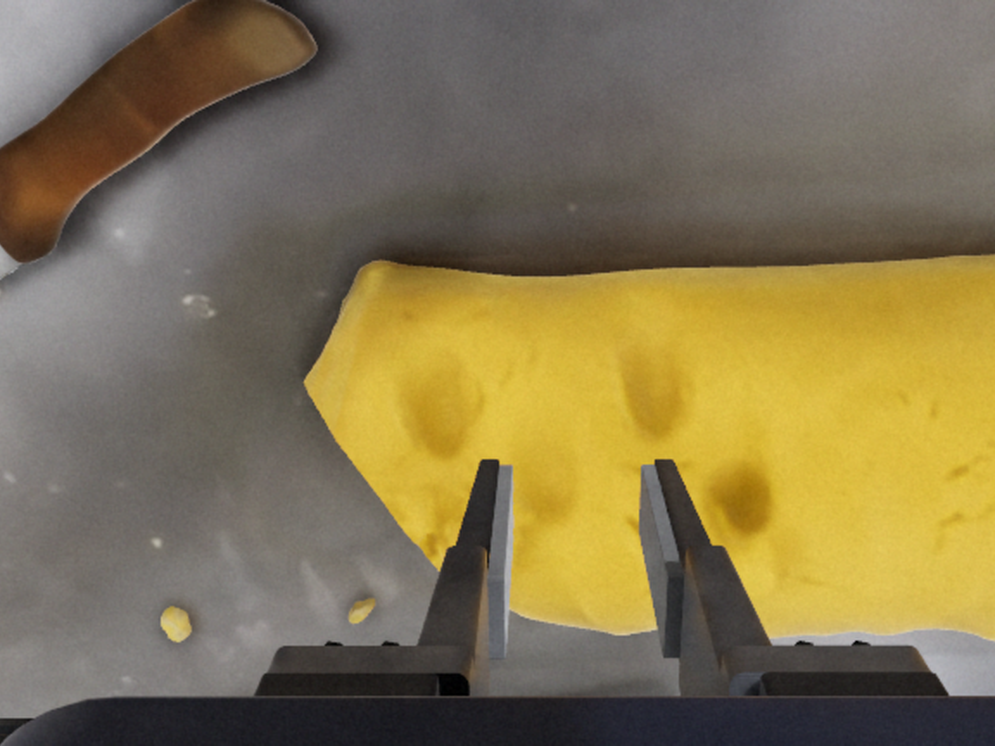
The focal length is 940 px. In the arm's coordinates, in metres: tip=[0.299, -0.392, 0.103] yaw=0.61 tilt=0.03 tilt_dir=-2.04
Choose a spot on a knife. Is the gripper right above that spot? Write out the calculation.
Knife: at (123, 120)
Where the gripper would land: (575, 361)
Error right in the picture: about -0.151 m
Error up in the picture: about 0.072 m
Picture right, in the arm's axes = (cos(yaw), sin(yaw)) = (cos(0.61), sin(0.61)) = (0.820, 0.573)
Picture up, in the arm's axes = (-sin(yaw), cos(yaw)) = (-0.573, 0.820)
Move = error right * picture right + error up * picture up = -0.151 * (0.820, 0.573) + 0.072 * (-0.573, 0.820) = (-0.165, -0.027) m
Target = tip + move = (0.299, -0.392) + (-0.165, -0.027) = (0.134, -0.419) m
Distance to move = sqrt((-0.165)^2 + (-0.027)^2) = 0.167 m
Lined up (within 0.02 m)? 0.167 >= 0.02, so no
